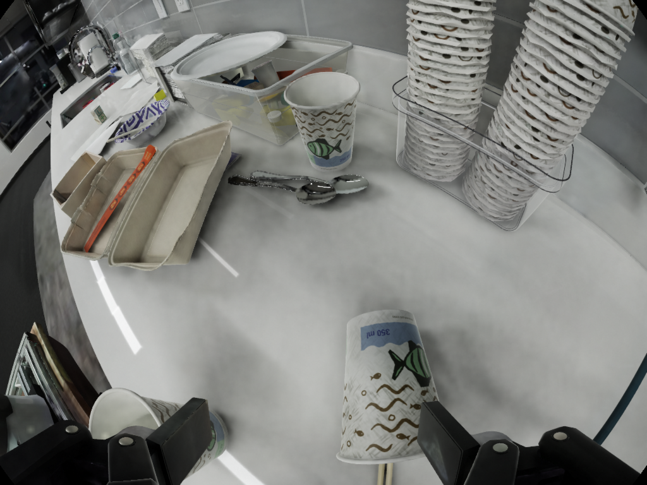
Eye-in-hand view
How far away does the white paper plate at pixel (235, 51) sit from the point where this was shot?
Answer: 0.430 meters
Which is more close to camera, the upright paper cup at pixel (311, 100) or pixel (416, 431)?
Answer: Pixel (416, 431)
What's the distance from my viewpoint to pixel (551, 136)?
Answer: 0.163 meters
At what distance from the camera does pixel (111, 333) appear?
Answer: 0.274 meters
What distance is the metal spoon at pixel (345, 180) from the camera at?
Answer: 0.343 meters
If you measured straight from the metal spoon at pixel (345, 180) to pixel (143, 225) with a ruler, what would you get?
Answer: 0.299 meters
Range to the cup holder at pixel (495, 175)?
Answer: 0.238 meters
